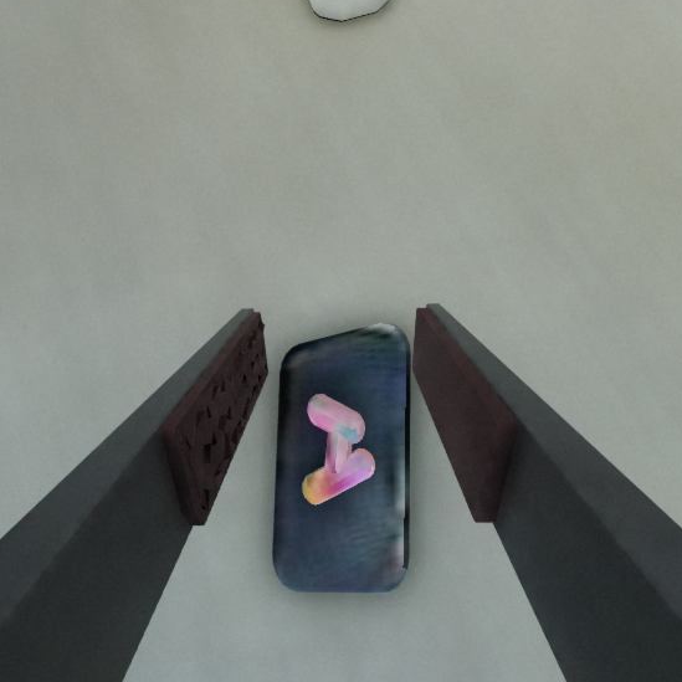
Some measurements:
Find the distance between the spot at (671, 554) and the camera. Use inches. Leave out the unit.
1.0
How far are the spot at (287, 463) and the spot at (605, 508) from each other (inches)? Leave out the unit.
4.8
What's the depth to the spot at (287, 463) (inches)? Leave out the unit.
5.4
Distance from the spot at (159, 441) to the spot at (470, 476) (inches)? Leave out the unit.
1.8
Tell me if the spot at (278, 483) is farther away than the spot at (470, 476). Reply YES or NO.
YES.
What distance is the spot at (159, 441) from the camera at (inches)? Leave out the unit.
1.8
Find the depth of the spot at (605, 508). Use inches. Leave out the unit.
1.2
